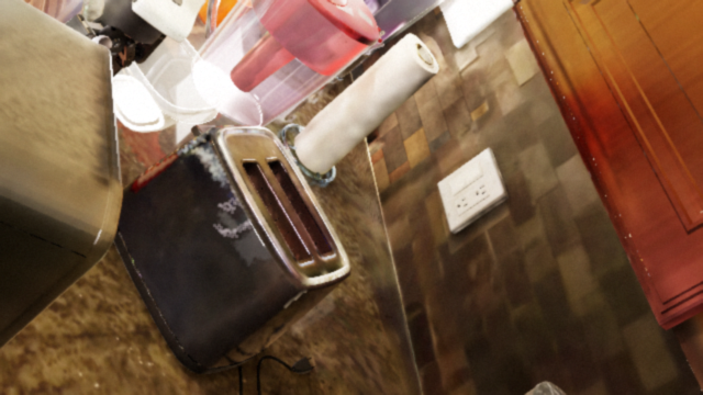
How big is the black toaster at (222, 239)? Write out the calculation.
Real size: about 24.9 cm
Edge pixels: (170, 152), (280, 335)
Size in the image = sqrt((280 - 170)^2 + (335 - 152)^2) = 214 px
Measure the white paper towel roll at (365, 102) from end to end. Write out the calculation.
Real size: about 29.0 cm
Edge pixels: (300, 162), (427, 48)
Size in the image = sqrt((427 - 300)^2 + (162 - 48)^2) = 171 px
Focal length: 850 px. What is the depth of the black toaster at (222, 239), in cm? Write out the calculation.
Depth = focal length * real size / size in the image = 850 * 24.9 / 214 = 98.9 cm
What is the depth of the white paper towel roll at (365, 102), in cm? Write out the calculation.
Depth = focal length * real size / size in the image = 850 * 29.0 / 171 = 144.2 cm
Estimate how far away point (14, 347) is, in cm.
82.6
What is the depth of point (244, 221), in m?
0.925
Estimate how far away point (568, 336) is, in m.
1.196
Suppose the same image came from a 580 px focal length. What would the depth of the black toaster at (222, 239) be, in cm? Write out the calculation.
Depth = focal length * real size / size in the image = 580 * 24.9 / 214 = 67.5 cm
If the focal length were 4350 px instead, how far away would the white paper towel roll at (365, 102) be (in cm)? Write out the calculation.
Depth = focal length * real size / size in the image = 4350 * 29.0 / 171 = 737.7 cm
